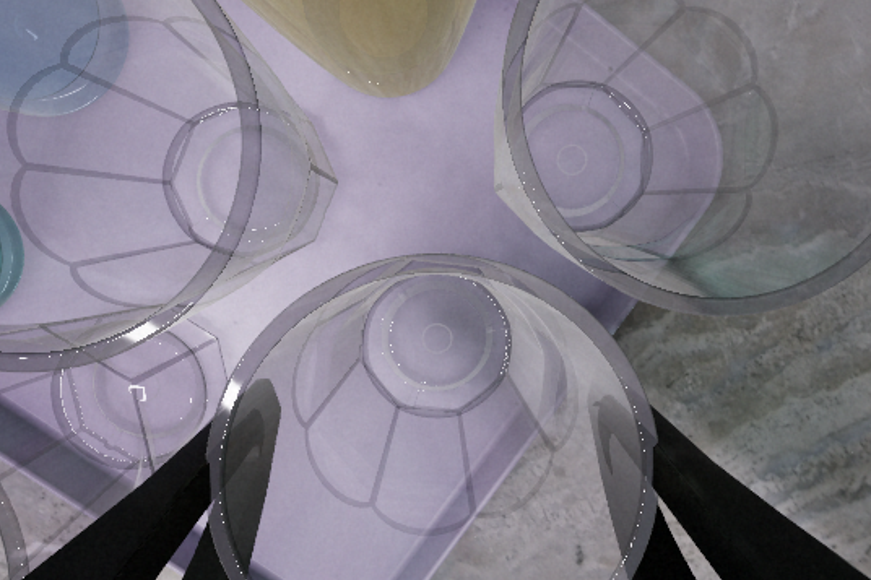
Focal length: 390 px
Q1. What lateral offset do the fingertips have to make up to be aligned with the clear glass near <0, 181>?
A1. 10.7cm to the left

Q2. What's the camera depth reading for the clear glass near <0, 181>?
A2. 9.8cm

Q3. Determine if the clear container near <680, 60> is positioned left of the end effector.
A3. no

